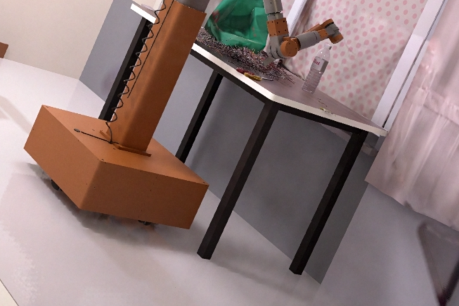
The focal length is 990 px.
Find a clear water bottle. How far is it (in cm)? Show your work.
Pixel: (311, 81)
Edges: (307, 92), (326, 48)
Apparent span = sqrt((326 - 307)**2 + (92 - 48)**2) = 48 px
True span ~ 20.8 cm
Depth = focal length * true span / apparent span = 990 * 20.8 / 48 = 429.0 cm
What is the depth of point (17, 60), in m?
6.019
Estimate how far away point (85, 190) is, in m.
3.763
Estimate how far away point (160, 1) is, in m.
5.817
